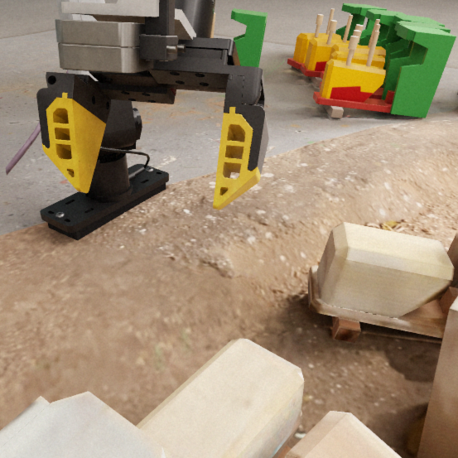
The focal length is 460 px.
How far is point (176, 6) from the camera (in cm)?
28.8
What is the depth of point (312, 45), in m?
1.236
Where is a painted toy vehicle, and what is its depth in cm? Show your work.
Location: (431, 58)
Edge pixels: (324, 71), (443, 71)
Apparent size = 443 − 324 = 119 px
True size ≈ 24.2 cm
Depth = focal length × true size ÷ apparent size = 460 × 24.2 ÷ 119 = 93.5 cm
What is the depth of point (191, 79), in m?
0.291
